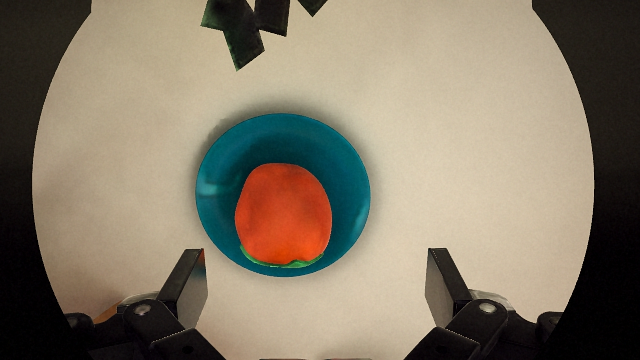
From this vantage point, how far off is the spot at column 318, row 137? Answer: Roughly 25.8 cm.
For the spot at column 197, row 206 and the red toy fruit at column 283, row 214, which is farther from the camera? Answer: The spot at column 197, row 206.
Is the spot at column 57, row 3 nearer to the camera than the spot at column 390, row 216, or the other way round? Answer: The spot at column 57, row 3.
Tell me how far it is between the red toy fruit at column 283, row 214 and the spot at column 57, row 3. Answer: Roughly 21.7 cm.
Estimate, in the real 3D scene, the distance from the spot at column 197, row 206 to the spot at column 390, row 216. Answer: Roughly 11.3 cm.
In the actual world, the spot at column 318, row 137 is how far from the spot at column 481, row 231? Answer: Roughly 11.9 cm.
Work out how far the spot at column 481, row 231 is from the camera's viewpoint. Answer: Roughly 29.2 cm.
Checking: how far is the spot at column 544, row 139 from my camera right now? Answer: Roughly 27.3 cm.
